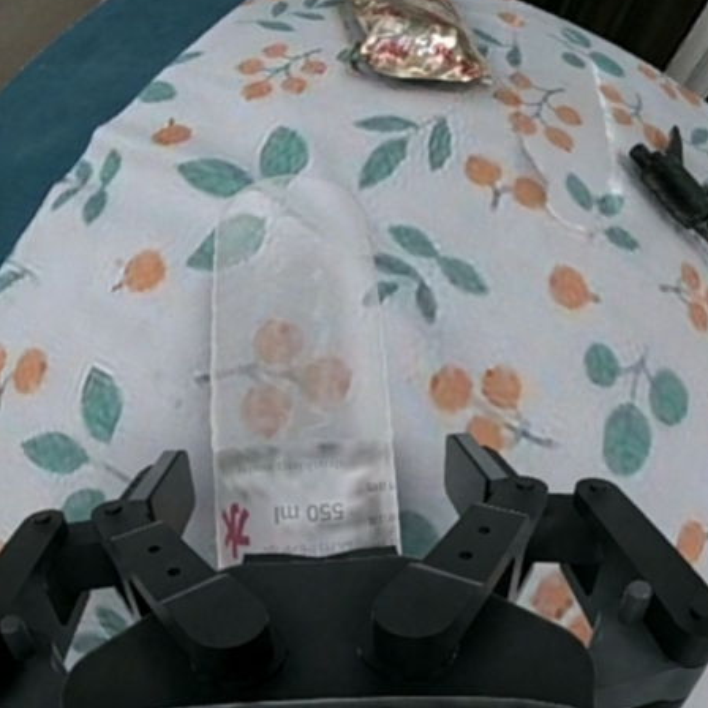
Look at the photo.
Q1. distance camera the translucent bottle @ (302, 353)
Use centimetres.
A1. I'd say 13 centimeters.

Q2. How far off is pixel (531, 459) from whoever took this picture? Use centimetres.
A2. Somewhere near 19 centimeters.

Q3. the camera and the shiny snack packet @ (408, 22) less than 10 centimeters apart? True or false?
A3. False.

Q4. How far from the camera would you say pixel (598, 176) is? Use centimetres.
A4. The camera is 25 centimeters from pixel (598, 176).

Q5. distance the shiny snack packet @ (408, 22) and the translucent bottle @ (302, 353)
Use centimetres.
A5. Best guess: 25 centimeters.

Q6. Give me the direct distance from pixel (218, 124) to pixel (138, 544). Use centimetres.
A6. I get 25 centimeters.

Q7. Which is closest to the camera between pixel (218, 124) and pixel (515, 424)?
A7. Closer: pixel (515, 424)

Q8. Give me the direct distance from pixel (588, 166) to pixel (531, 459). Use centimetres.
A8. Looks like 19 centimeters.

